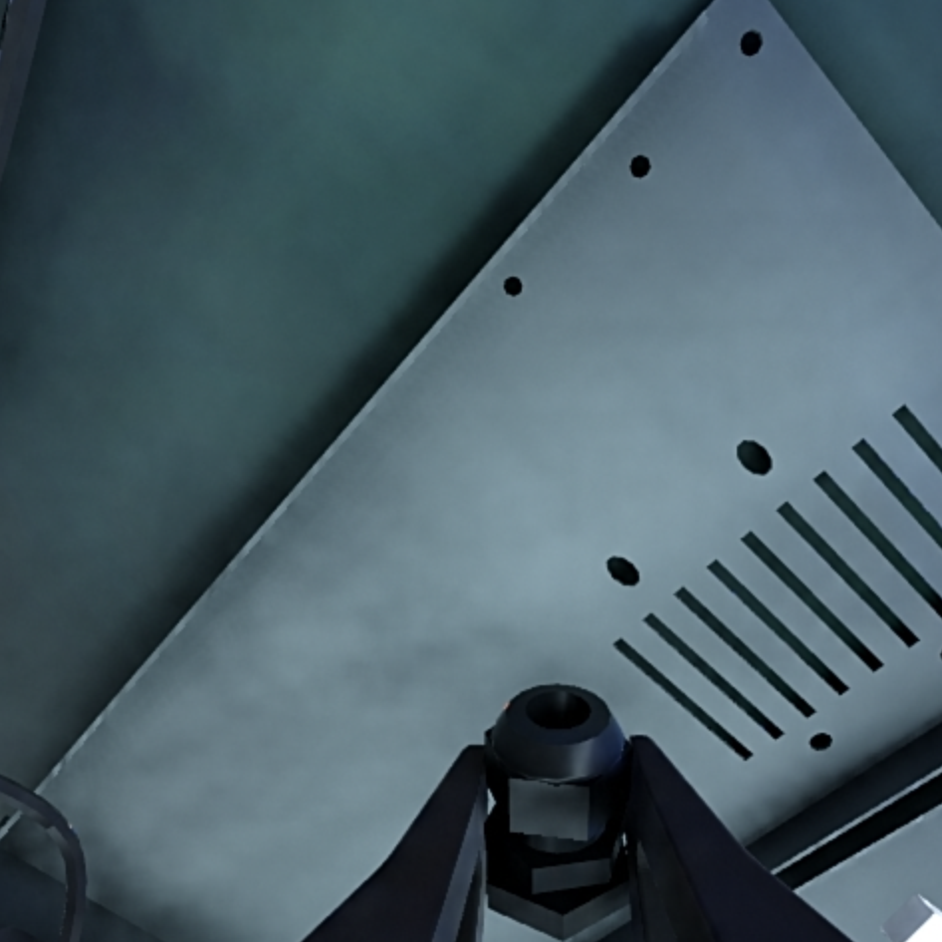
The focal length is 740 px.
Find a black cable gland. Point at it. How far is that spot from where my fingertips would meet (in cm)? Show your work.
Where the fingertips would meet: pixel (556, 775), depth ≈ 11.2 cm
Black cable gland: pixel (532, 831), depth ≈ 9.9 cm
Ahead = object depth - fingertip depth = 9.9 - 11.2 = -1.3 cm
Right of the fingertips ≈ -0.4 cm
Down from the fingertips ≈ 0.4 cm
Total distance = sqrt(ahead^2 + right^2 + down^2) = sqrt((-1.3)^2 + (-0.4)^2 + 0.4^2) = 1.4 cm
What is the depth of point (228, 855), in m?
0.16
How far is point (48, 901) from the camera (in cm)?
15.8
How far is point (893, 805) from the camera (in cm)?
13.7
